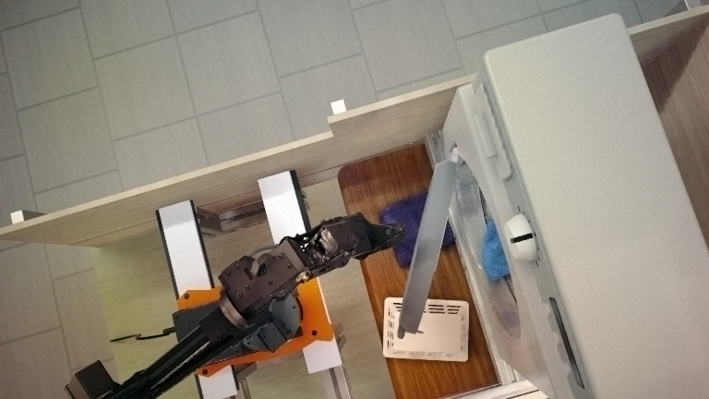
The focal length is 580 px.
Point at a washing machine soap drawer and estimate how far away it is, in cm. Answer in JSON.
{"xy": [493, 144], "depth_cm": 62.2}
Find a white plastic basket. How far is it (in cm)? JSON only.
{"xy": [447, 340], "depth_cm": 95.4}
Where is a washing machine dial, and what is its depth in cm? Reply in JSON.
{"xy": [516, 239], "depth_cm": 59.3}
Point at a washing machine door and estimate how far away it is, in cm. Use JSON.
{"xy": [440, 181], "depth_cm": 74.3}
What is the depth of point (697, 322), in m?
0.540
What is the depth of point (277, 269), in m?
0.575
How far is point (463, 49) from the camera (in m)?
1.971
